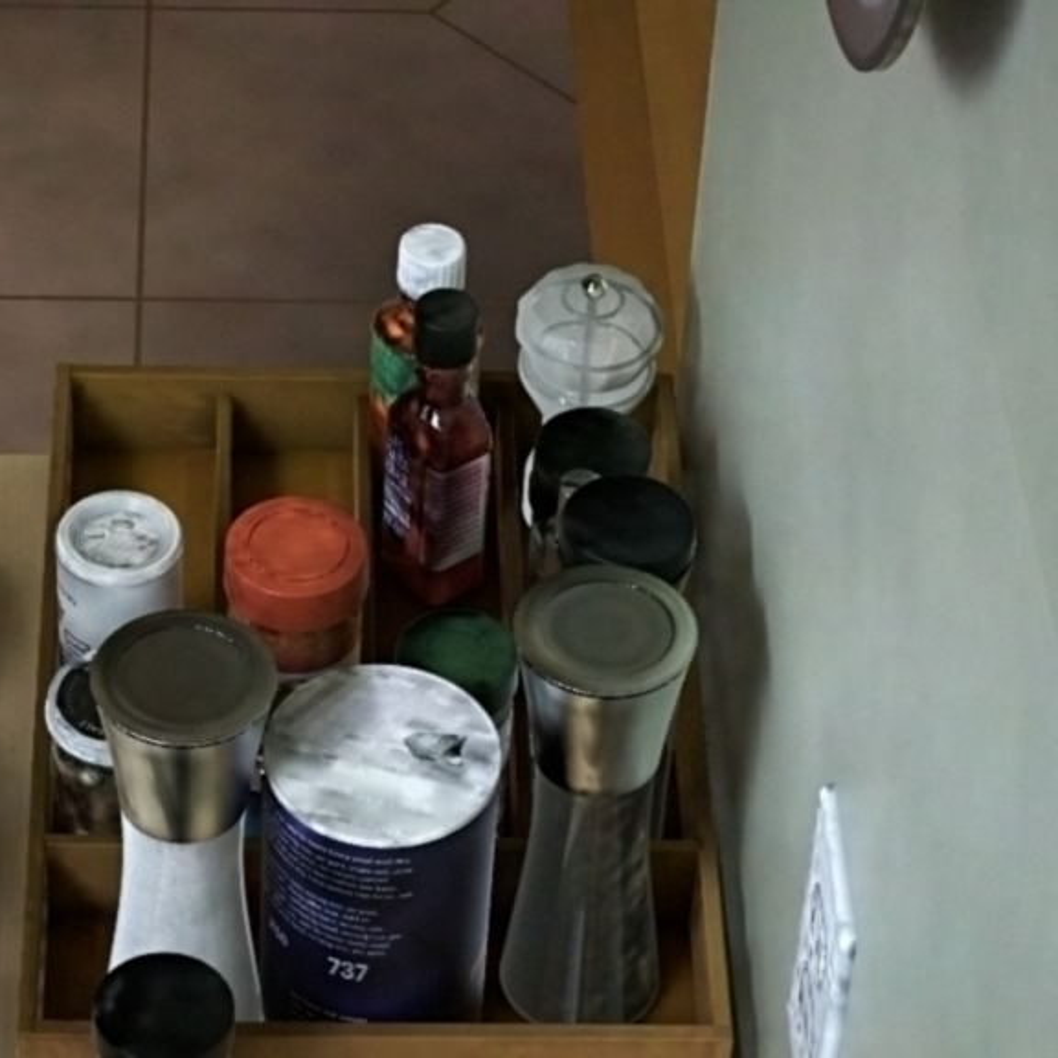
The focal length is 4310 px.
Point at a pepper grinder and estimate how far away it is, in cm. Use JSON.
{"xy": [548, 957], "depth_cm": 161.3}
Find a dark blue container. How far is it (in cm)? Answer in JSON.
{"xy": [377, 823], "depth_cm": 152.3}
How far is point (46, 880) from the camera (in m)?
1.655
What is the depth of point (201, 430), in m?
1.849
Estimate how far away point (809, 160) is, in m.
1.465
